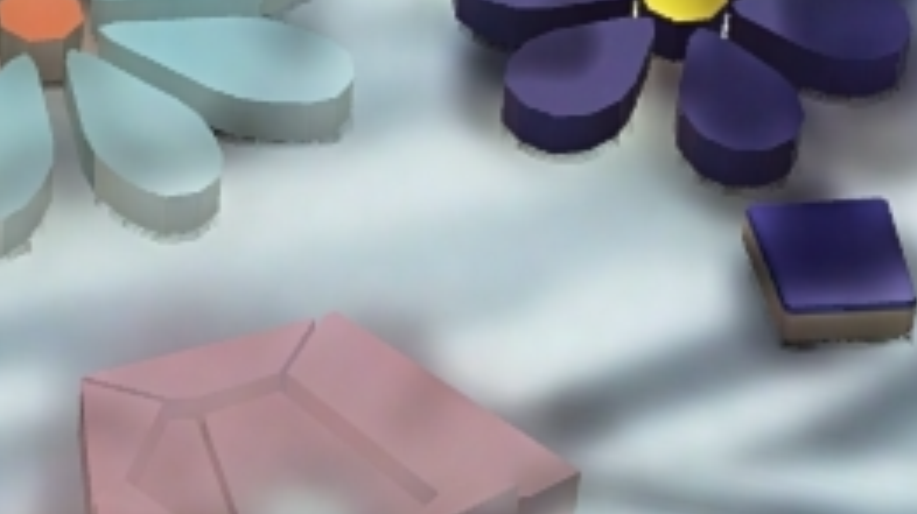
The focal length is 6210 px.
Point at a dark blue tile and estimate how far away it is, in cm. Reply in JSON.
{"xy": [813, 243], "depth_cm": 43.2}
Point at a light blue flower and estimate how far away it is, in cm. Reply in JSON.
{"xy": [169, 29], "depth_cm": 44.3}
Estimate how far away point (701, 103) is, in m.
0.441
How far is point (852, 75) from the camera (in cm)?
44.7
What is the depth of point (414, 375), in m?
0.417
